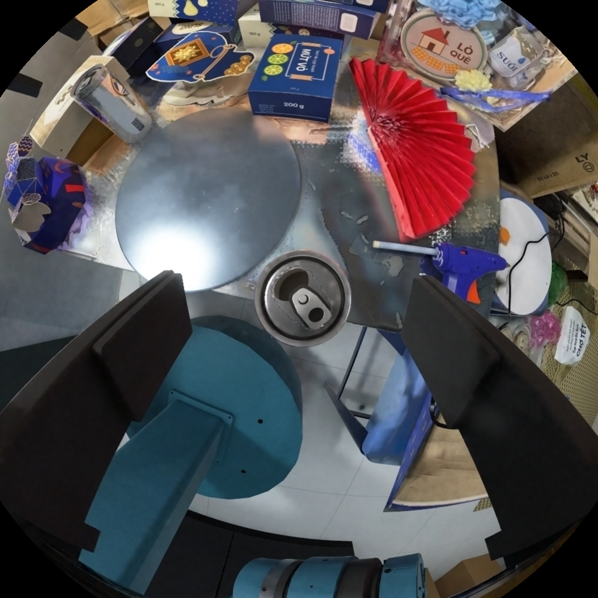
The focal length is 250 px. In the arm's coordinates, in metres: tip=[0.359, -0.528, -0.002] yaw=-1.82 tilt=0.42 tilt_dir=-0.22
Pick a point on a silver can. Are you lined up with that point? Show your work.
Silver can: pixel (284, 305)
Going straight down, the gripper lands at: (298, 299)
Error right in the image: about -0.008 m
Error up in the image: about -0.003 m
Image right, in the arm's axes = (cos(yaw), sin(yaw)) = (cos(-1.82), sin(-1.82)) = (-0.247, -0.969)
Image up, in the arm's axes = (-sin(yaw), cos(yaw)) = (0.969, -0.247)
Move = error right * image right + error up * image up = -0.008 * (-0.247, -0.969) + (-0.003) * (0.969, -0.247) = (-0.001, 0.008) m
Goal = tip + move = (0.359, -0.528) + (-0.001, 0.008) = (0.358, -0.520) m
Distance to move = sqrt((-0.001)^2 + 0.008^2) = 0.008 m
Lined up (within 0.02 m)? 0.008 < 0.02, so yes
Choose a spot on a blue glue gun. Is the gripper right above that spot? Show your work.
Blue glue gun: pixel (465, 264)
Going straight down, the gripper lands at: (298, 299)
Error right in the image: about 0.179 m
Error up in the image: about 0.038 m
Image right, in the arm's axes = (cos(yaw), sin(yaw)) = (cos(-1.82), sin(-1.82)) = (-0.247, -0.969)
Image up, in the arm's axes = (-sin(yaw), cos(yaw)) = (0.969, -0.247)
Move = error right * image right + error up * image up = 0.179 * (-0.247, -0.969) + 0.038 * (0.969, -0.247) = (-0.007, -0.183) m
Goal = tip + move = (0.359, -0.528) + (-0.007, -0.183) = (0.352, -0.711) m
Distance to move = sqrt((-0.007)^2 + (-0.183)^2) = 0.183 m
Lined up (within 0.02 m)? 0.183 >= 0.02, so no
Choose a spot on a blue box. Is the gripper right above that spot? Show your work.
Blue box: pixel (308, 82)
Going straight down, the gripper lands at: (298, 299)
Error right in the image: about 0.006 m
Error up in the image: about 0.240 m
Image right, in the arm's axes = (cos(yaw), sin(yaw)) = (cos(-1.82), sin(-1.82)) = (-0.247, -0.969)
Image up, in the arm's axes = (-sin(yaw), cos(yaw)) = (0.969, -0.247)
Move = error right * image right + error up * image up = 0.006 * (-0.247, -0.969) + 0.240 * (0.969, -0.247) = (0.231, -0.065) m
Goal = tip + move = (0.359, -0.528) + (0.231, -0.065) = (0.590, -0.593) m
Distance to move = sqrt(0.231^2 + (-0.065)^2) = 0.240 m
Lined up (within 0.02 m)? 0.240 >= 0.02, so no
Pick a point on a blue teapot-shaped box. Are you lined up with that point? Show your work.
Blue teapot-shaped box: pixel (208, 53)
Going straight down, the gripper lands at: (298, 299)
Error right in the image: about -0.127 m
Error up in the image: about 0.323 m
Image right, in the arm's axes = (cos(yaw), sin(yaw)) = (cos(-1.82), sin(-1.82)) = (-0.247, -0.969)
Image up, in the arm's axes = (-sin(yaw), cos(yaw)) = (0.969, -0.247)
Move = error right * image right + error up * image up = -0.127 * (-0.247, -0.969) + 0.323 * (0.969, -0.247) = (0.344, 0.043) m
Goal = tip + move = (0.359, -0.528) + (0.344, 0.043) = (0.703, -0.485) m
Distance to move = sqrt(0.344^2 + 0.043^2) = 0.347 m
Lined up (within 0.02 m)? 0.347 >= 0.02, so no
